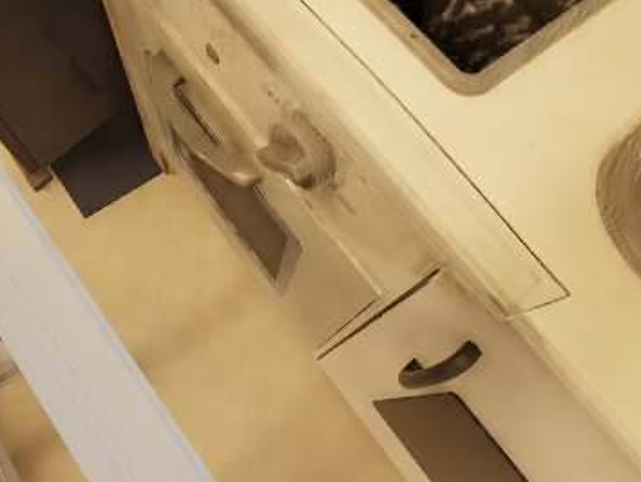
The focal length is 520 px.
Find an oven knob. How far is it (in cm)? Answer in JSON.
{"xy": [306, 149], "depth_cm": 24.4}
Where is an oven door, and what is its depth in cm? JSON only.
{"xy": [223, 163], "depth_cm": 35.2}
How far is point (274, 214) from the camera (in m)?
0.378
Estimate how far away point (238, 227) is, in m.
0.530
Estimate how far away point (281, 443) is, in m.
0.624
